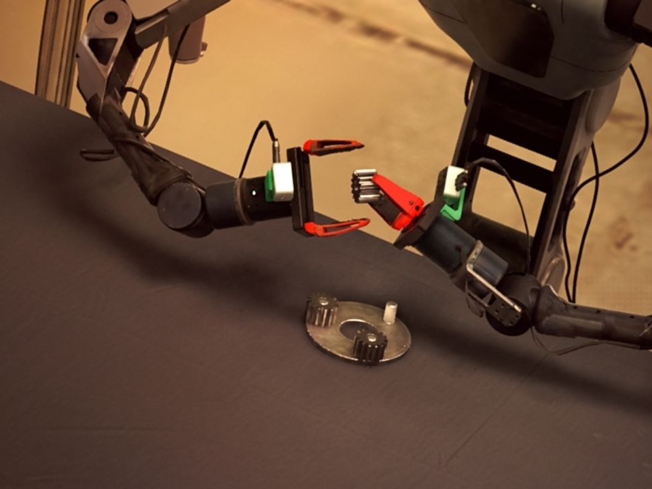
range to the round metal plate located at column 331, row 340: 4.48 meters
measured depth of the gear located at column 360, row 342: 4.45 meters
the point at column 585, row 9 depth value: 4.48 meters
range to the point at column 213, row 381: 4.37 meters
